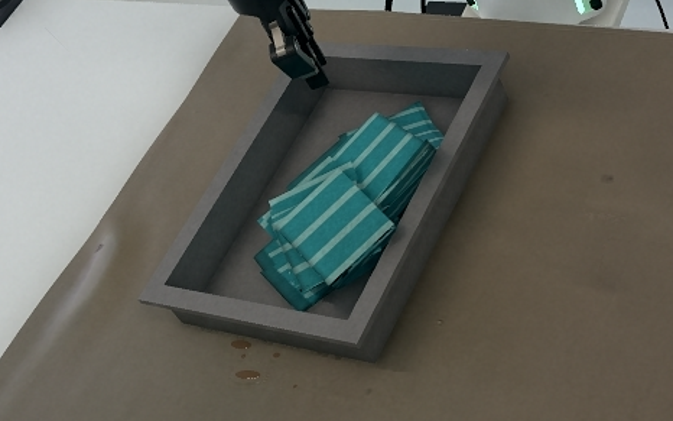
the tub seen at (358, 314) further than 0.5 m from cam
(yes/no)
yes
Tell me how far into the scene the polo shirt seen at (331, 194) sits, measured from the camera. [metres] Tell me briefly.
1.29 m.
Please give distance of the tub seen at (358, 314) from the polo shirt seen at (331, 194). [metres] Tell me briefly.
Straight line: 0.13 m.
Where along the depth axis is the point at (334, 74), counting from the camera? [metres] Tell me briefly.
1.52 m.
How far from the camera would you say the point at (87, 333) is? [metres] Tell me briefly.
That's 1.46 m.
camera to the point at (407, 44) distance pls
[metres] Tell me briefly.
Roughly 1.55 m.
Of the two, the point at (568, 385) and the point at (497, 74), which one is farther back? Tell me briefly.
Probably the point at (497, 74).
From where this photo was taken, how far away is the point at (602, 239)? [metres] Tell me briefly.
It's 1.25 m away.
